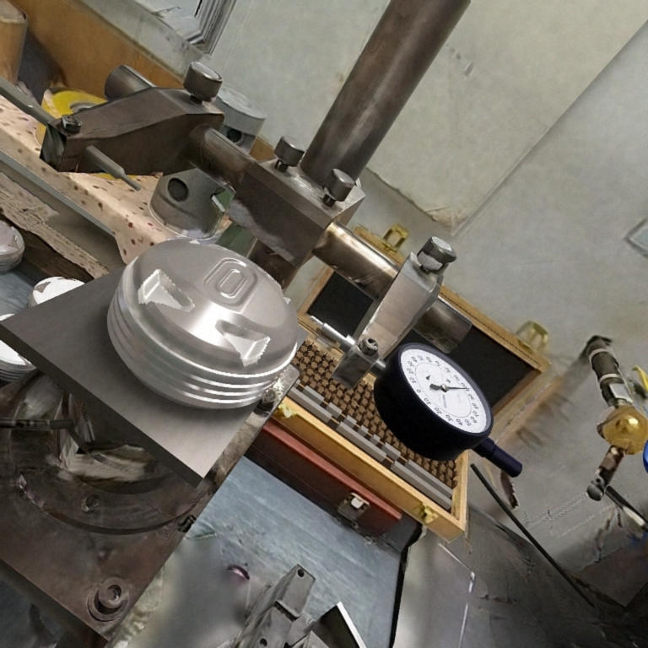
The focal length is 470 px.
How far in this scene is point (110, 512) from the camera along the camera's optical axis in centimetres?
25.7

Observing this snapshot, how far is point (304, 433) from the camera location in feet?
2.04

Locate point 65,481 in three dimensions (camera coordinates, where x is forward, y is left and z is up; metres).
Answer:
(0.257, 0.140, -0.085)

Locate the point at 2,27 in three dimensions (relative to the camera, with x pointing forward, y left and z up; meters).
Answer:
(0.565, 0.383, 0.353)

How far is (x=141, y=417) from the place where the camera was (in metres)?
0.19

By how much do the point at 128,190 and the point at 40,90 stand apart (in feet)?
0.68

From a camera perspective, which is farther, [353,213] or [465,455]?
[465,455]

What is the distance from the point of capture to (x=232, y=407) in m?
0.20

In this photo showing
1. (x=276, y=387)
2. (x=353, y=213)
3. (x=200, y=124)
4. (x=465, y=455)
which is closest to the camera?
(x=200, y=124)

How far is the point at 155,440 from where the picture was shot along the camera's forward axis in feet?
0.60

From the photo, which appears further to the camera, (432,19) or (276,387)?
(276,387)

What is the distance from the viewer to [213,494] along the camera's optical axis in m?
0.31

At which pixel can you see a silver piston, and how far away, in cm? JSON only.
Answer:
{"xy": [207, 320], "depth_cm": 18.3}

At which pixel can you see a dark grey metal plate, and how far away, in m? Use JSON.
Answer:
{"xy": [59, 332], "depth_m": 0.196}

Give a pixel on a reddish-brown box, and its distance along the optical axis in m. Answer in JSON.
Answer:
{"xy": [369, 502], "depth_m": 0.623}

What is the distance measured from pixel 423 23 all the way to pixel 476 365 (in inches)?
21.37

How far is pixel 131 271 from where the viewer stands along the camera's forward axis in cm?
19.4

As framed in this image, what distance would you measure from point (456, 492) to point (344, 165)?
0.53 m

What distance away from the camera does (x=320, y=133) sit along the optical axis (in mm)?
314

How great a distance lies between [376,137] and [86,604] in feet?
1.00
